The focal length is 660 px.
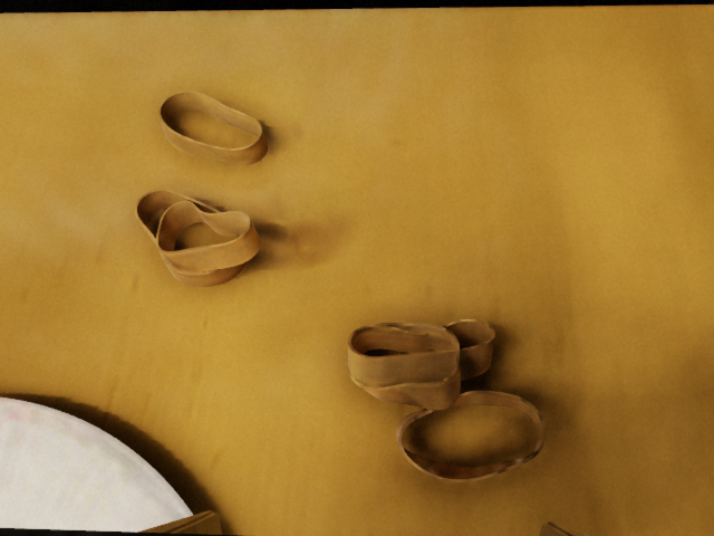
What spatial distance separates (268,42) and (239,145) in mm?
68

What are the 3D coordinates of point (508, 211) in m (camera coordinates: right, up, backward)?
(0.065, 0.024, -0.280)

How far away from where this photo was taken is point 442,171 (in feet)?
0.959

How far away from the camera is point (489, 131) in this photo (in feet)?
0.994

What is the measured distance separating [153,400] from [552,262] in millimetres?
164

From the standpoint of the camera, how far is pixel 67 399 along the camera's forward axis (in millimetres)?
246

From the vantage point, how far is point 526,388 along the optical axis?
0.789 feet

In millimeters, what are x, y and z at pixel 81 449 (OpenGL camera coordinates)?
(-91, -60, -223)

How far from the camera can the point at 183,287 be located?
0.879 feet

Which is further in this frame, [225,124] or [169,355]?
[225,124]

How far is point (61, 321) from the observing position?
263 millimetres

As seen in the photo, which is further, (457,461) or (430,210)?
(430,210)

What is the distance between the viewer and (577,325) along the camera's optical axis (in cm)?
25.2

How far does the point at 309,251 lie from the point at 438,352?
0.077m

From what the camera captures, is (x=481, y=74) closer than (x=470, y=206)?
No

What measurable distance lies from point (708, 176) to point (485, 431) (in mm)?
155

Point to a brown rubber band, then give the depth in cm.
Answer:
(228,115), 30.4 cm

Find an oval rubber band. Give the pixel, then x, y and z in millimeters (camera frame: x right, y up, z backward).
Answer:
(459, 472), at (34, -68, -220)

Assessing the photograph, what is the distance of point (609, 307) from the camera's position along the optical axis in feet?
0.838
